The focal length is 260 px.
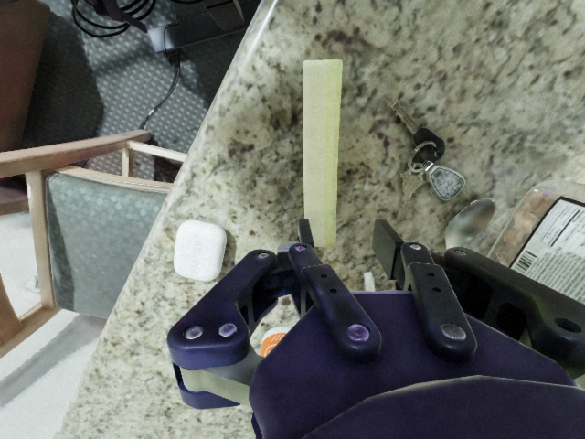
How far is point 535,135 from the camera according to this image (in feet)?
0.729

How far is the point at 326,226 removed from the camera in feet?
0.586

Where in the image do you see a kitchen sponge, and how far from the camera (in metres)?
(324, 79), 0.146 metres

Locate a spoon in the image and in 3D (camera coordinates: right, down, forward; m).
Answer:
(467,217), at (0.164, -0.002, 0.245)

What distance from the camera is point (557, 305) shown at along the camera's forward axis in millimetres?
86

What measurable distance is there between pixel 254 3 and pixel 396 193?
989 millimetres

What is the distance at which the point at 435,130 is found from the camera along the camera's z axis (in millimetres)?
220

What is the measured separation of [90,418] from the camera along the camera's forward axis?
0.360 meters

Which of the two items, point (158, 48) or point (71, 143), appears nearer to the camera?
point (71, 143)

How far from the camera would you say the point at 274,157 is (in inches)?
8.98

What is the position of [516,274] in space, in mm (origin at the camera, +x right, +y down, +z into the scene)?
(87, 21, 101)

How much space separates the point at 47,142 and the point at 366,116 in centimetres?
149.5

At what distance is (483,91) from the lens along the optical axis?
8.24 inches

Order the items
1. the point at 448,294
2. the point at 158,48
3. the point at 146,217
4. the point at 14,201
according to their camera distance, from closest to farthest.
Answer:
the point at 448,294
the point at 146,217
the point at 158,48
the point at 14,201

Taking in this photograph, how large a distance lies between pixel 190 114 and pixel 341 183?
3.535 feet

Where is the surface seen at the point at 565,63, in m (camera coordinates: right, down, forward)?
(0.211, -0.120, 0.202)

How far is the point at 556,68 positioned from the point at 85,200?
785 millimetres

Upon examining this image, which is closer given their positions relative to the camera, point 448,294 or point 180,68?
point 448,294

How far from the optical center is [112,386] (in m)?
0.336
